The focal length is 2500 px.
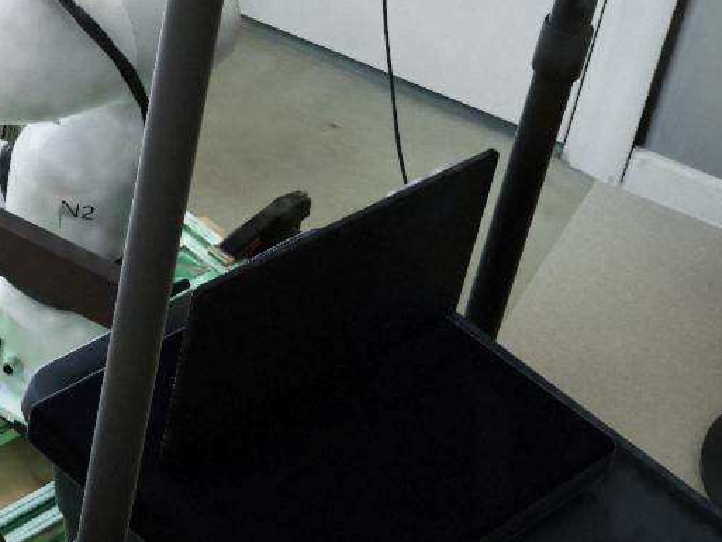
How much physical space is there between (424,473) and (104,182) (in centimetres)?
37.4

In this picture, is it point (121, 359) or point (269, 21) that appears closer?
point (121, 359)

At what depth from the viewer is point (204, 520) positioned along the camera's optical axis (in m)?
1.768

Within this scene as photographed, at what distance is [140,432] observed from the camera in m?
1.663

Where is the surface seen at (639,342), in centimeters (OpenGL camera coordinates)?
(40.1, -10.3, -360.3)

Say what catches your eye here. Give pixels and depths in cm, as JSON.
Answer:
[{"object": "laptop computer", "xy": [344, 484], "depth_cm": 182.4}]

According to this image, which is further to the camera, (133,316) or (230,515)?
(230,515)

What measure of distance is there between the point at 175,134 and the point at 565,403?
1.799 ft

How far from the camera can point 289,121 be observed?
3875 mm

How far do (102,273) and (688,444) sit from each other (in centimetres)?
195.5

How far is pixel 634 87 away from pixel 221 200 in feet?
2.151

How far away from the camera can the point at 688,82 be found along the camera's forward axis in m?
3.774

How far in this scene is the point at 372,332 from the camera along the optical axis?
192.6cm

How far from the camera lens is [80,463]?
5.928 feet

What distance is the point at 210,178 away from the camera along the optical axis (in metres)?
3.719

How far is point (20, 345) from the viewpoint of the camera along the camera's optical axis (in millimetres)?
2093

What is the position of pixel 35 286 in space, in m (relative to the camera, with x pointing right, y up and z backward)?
(-0.213, -0.010, -1.636)
